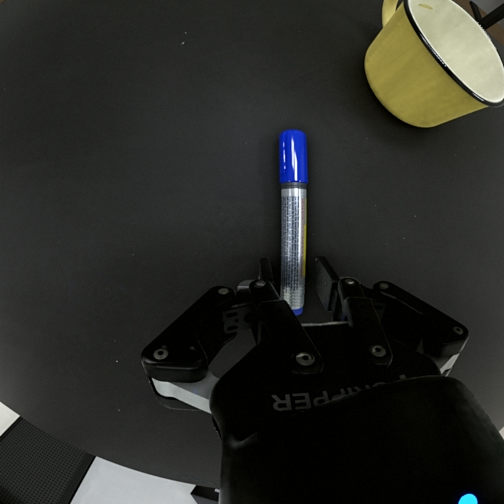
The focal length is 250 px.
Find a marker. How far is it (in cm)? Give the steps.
Location: (297, 265)
Opposite edges: (281, 248), (305, 248)
Size in the image = 305 - 281 = 24 px
Real size: about 1.6 cm
Distance = focal length * real size / size in the image = 250 * 1.6 / 24 = 16.7 cm
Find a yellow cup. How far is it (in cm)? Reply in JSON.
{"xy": [422, 58], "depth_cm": 8.7}
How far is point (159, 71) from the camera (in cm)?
15.4
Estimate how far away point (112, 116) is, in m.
0.158
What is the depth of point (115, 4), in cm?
13.6
